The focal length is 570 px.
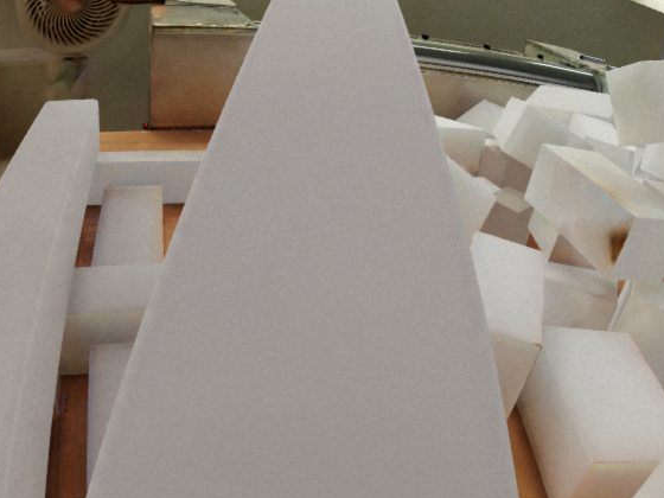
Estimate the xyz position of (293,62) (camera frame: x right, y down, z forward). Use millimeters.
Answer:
(-13, -64, 187)

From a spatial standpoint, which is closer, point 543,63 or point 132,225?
point 132,225

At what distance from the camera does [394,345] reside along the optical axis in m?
0.093

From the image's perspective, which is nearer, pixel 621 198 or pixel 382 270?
pixel 382 270

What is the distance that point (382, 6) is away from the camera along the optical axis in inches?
9.96

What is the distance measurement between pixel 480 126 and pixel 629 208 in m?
0.408

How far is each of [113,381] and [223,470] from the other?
0.776 feet

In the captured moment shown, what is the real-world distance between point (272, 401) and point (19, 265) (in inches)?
8.27

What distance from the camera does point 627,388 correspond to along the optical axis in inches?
11.88

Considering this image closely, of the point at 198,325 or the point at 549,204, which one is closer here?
the point at 198,325

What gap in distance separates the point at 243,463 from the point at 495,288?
0.265m

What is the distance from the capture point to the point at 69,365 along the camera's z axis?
1.020ft

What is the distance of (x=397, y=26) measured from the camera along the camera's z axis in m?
0.229

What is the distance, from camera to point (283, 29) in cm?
21.6

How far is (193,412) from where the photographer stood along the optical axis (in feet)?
0.262

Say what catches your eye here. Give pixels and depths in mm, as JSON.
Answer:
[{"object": "loose foam block", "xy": [650, 235], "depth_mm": 350}, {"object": "long white foam bar", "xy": [323, 344], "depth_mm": 92}]

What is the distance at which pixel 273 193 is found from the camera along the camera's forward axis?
0.125m

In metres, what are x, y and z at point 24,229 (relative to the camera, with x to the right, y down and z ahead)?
(-0.161, -0.013, 0.268)
